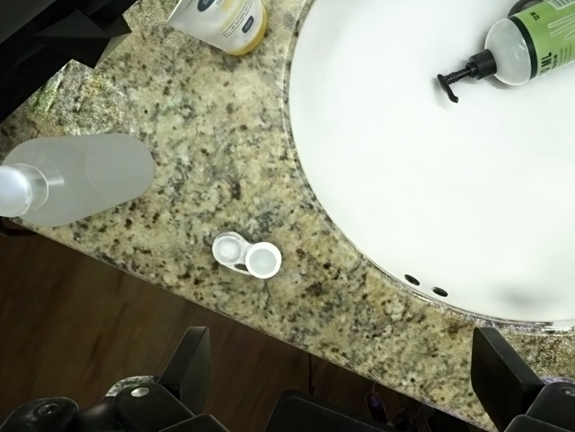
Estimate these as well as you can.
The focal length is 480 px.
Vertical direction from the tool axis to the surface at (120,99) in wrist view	Up
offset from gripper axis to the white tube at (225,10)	2.4 inches to the left and 5.7 inches up
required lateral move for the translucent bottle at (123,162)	Left
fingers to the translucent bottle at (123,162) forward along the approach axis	7.8 inches
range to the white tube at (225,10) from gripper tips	8.4 inches
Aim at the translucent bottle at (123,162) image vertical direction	Up
